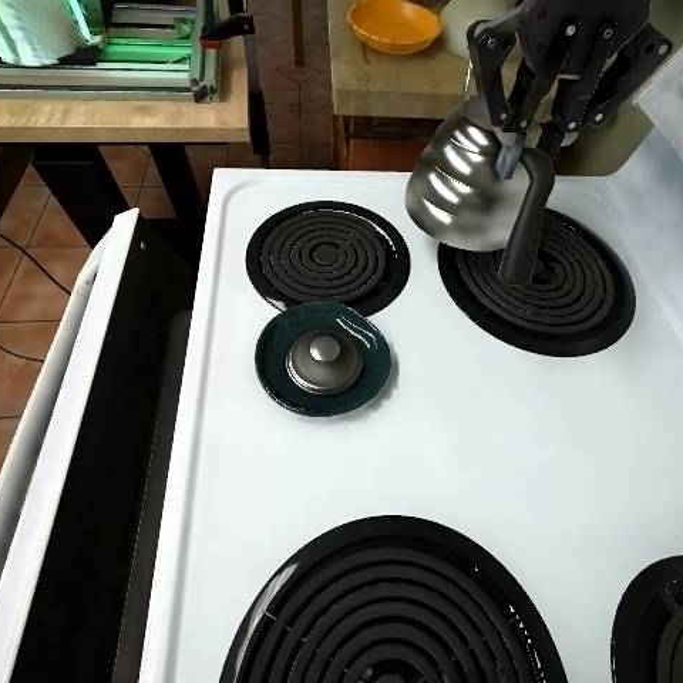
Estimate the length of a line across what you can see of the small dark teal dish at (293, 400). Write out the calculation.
Actual span ≈ 13.0 cm
Edges: (255, 359), (391, 359)
Span in pixels = 391 − 255 = 136 px
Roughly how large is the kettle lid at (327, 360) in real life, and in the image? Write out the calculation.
Actual span ≈ 7.4 cm
Edges: (286, 360), (362, 360)
Span in pixels = 362 − 286 = 76 px
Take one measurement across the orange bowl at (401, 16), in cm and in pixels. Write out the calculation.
Actual span ≈ 17.5 cm
Edges: (352, 27), (442, 27)
Span in pixels = 442 − 352 = 90 px
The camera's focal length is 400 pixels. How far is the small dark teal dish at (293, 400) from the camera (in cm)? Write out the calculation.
Distance from the camera = focal length × actual span / span in pixels = 400 × 13.0 / 136 = 38.2 cm
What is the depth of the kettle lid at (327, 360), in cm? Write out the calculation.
Distance from the camera = focal length × actual span / span in pixels = 400 × 7.4 / 76 = 38.9 cm
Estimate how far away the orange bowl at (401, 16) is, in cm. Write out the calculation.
Distance from the camera = focal length × actual span / span in pixels = 400 × 17.5 / 90 = 77.8 cm
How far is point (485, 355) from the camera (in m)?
0.429
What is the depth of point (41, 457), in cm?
40.9
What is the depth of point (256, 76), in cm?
72.0
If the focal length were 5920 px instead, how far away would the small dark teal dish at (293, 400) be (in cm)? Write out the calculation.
Distance from the camera = focal length × actual span / span in pixels = 5920 × 13.0 / 136 = 565.9 cm
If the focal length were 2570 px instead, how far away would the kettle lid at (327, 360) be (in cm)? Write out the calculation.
Distance from the camera = focal length × actual span / span in pixels = 2570 × 7.4 / 76 = 250.2 cm
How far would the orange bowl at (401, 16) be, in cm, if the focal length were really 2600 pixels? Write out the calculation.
Distance from the camera = focal length × actual span / span in pixels = 2600 × 17.5 / 90 = 505.6 cm
